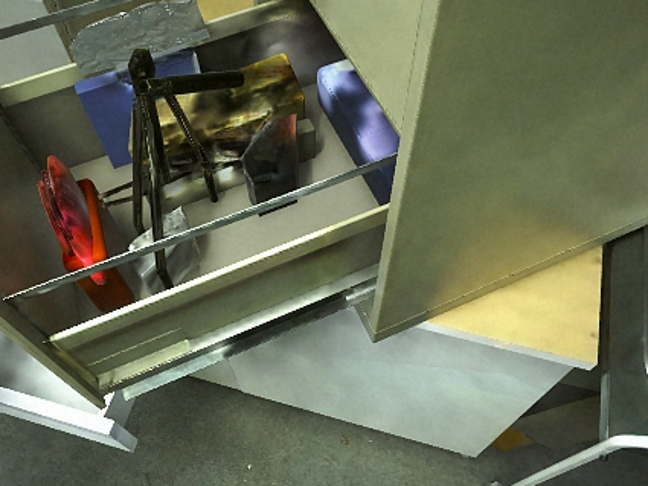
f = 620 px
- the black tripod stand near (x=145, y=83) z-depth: 0.59 metres.
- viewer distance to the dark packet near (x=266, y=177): 0.74 metres.
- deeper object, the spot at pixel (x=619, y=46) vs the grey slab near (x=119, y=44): The grey slab near (x=119, y=44).
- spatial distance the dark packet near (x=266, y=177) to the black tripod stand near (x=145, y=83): 0.19 metres.
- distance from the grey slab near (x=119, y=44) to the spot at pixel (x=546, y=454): 1.48 metres.
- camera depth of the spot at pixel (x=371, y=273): 0.70 metres.
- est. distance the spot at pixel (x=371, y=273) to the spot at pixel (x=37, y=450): 1.36 metres.
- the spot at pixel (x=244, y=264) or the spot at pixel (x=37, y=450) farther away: The spot at pixel (x=37, y=450).
